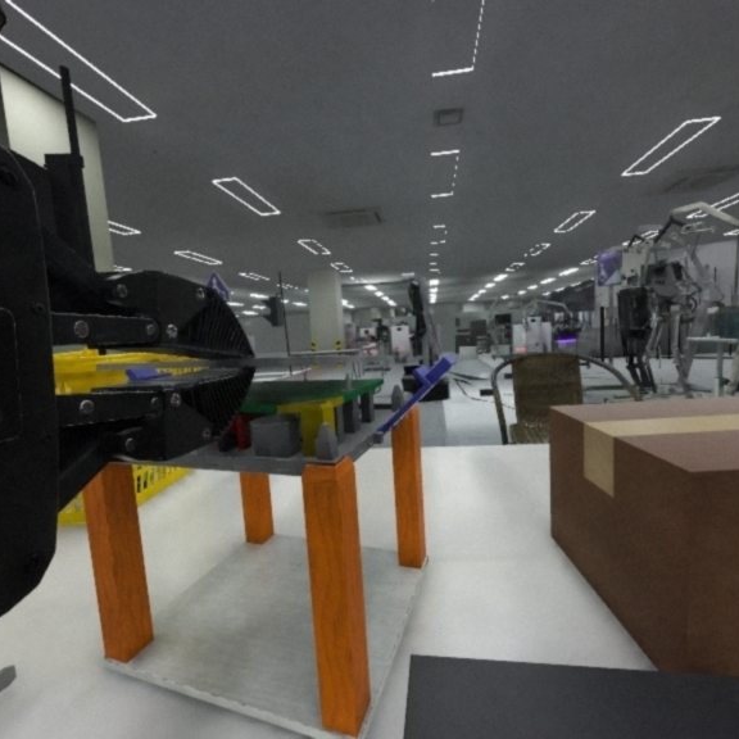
Query: Required end-effector translation to the board at [323, 393] (mm)?
Result: 44 to the right, 18 down, 29 forward
Query: How distant is the stand at [279, 666] from the gripper fingertips (mm)? Leave out the unit.
Result: 175
